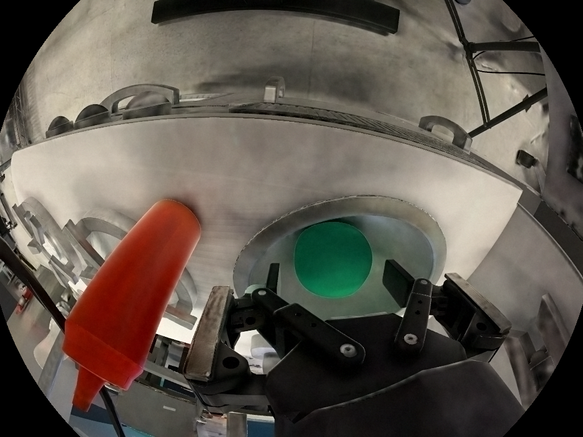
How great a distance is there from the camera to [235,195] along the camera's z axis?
102mm

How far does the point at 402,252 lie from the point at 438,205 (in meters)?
0.080

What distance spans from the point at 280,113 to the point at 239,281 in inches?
4.30

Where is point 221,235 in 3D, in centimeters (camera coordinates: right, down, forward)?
(-4.1, 1.0, 11.8)

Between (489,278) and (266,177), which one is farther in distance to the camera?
(489,278)

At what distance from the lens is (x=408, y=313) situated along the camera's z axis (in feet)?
0.247

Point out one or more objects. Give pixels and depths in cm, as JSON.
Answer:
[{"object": "green ball", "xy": [329, 267], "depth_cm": 14.3}, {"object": "red ketchup bottle", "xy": [118, 289], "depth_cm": 5.3}]

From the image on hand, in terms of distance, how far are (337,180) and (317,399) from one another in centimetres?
8.9

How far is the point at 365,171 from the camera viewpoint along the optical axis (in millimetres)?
92

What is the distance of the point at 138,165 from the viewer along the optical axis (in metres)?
0.091

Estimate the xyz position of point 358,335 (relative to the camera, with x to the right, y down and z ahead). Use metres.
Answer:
(0.028, 0.048, 0.074)

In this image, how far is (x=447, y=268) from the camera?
134mm

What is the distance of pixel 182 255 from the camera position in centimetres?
9.0

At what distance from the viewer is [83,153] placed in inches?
3.30

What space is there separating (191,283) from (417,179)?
0.165 metres

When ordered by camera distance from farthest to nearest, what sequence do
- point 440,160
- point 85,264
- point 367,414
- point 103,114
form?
point 85,264 → point 103,114 → point 440,160 → point 367,414

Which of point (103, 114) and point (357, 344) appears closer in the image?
point (357, 344)

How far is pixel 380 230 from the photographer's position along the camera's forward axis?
0.178m
